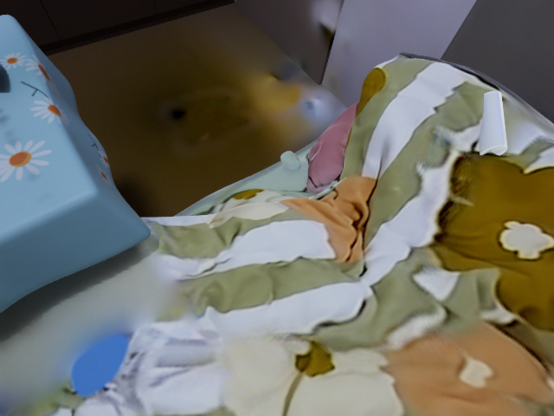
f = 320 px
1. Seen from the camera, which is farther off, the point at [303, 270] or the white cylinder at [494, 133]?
the white cylinder at [494, 133]
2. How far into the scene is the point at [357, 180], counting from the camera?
587 mm
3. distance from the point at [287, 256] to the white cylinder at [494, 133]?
437 mm
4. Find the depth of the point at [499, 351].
500 mm
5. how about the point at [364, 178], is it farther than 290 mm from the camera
yes
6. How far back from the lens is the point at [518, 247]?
515 mm
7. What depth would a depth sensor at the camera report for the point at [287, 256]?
506 mm
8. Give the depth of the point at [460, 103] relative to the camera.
601 mm
